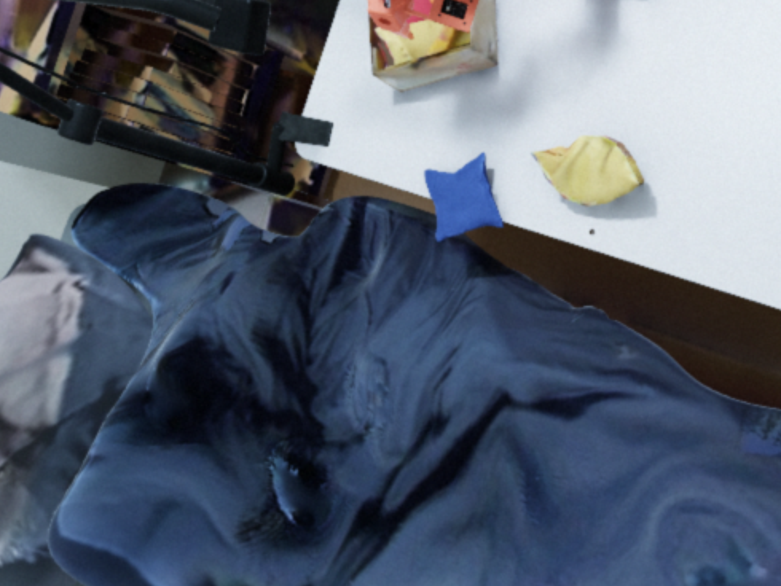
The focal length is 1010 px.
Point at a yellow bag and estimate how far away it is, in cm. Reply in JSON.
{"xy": [614, 171], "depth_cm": 111.4}
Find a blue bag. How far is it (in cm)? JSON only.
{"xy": [469, 185], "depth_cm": 123.8}
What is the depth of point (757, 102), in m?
1.12
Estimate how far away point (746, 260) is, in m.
1.10
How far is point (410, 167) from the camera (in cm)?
131.5
